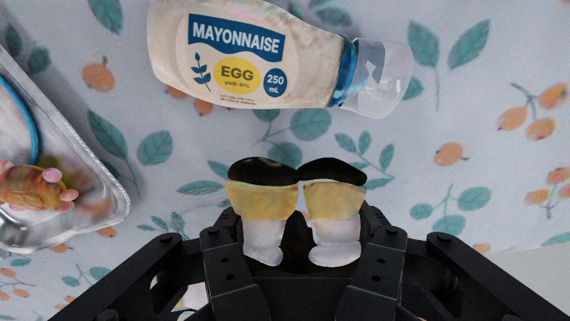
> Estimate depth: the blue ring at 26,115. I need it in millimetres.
About 225mm
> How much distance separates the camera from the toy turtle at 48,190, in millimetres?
About 241mm
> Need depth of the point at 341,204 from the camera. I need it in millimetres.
About 126mm
